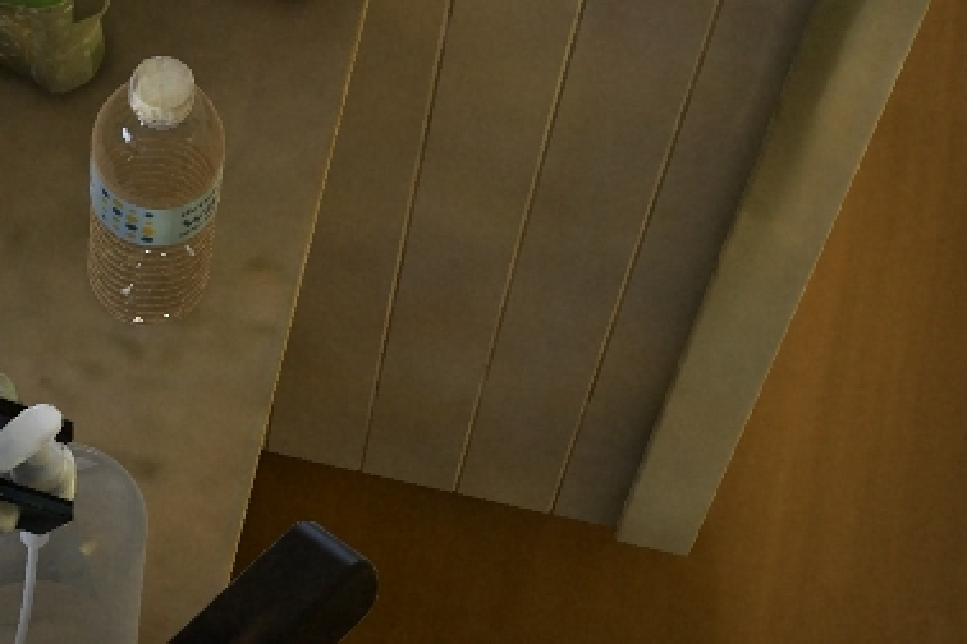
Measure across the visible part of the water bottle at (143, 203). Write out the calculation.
Actual size: about 5.8 cm
Endpoints: (92, 201), (217, 206)
Size in pixels = sqrt((217 - 92)^2 + (206 - 201)^2) = 125 px
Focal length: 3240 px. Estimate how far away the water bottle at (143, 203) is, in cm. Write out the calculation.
Distance = focal length * actual size / size in pixels = 3240 * 5.8 / 125 = 150.3 cm
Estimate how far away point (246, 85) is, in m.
1.680
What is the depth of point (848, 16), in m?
1.843
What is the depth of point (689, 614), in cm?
250.9
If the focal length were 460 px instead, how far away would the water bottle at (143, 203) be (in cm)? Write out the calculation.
Distance = focal length * actual size / size in pixels = 460 * 5.8 / 125 = 21.3 cm
